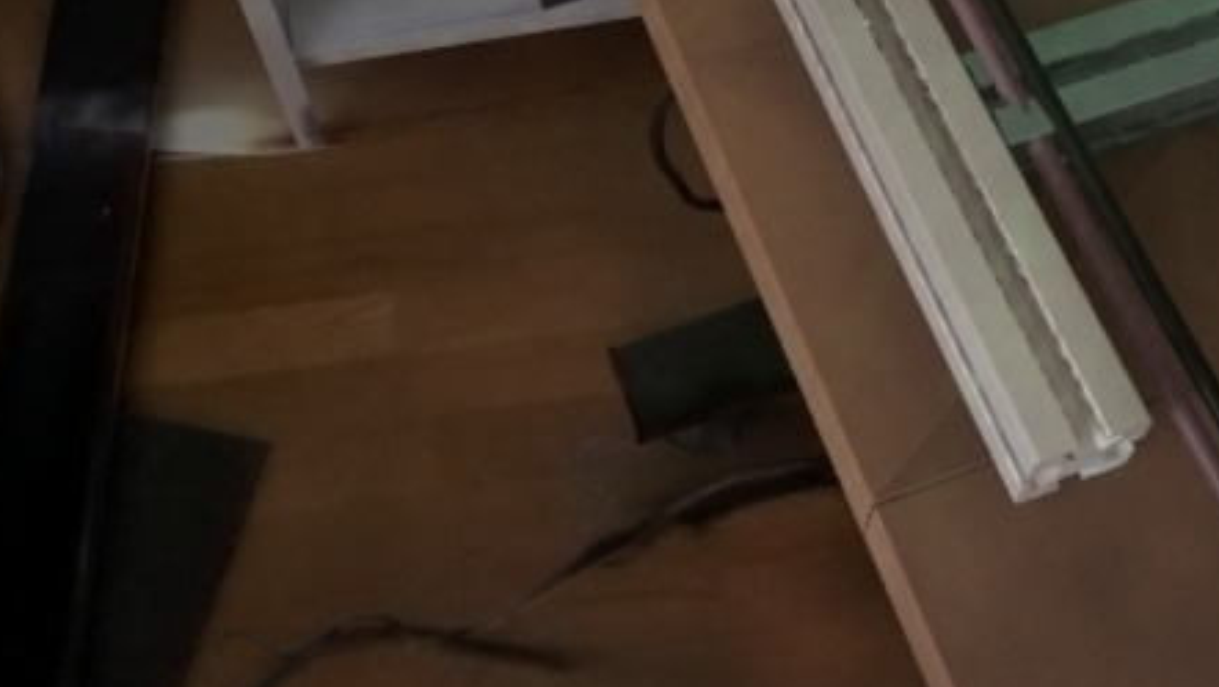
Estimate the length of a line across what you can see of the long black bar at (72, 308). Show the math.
Actual size ≈ 10.1 cm
Edges: (0, 298), (129, 316)
Size in the image = √((129 - 0)² + (316 - 298)²) = 130 px
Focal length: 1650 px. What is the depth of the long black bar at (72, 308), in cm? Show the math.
Depth = focal length · actual size / size in the image = 1650 · 10.1 / 130 = 128.2 cm
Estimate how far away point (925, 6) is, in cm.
54.4
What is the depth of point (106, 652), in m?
1.177
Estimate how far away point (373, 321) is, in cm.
131.2
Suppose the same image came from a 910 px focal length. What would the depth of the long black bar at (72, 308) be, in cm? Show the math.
Depth = focal length · actual size / size in the image = 910 · 10.1 / 130 = 70.7 cm
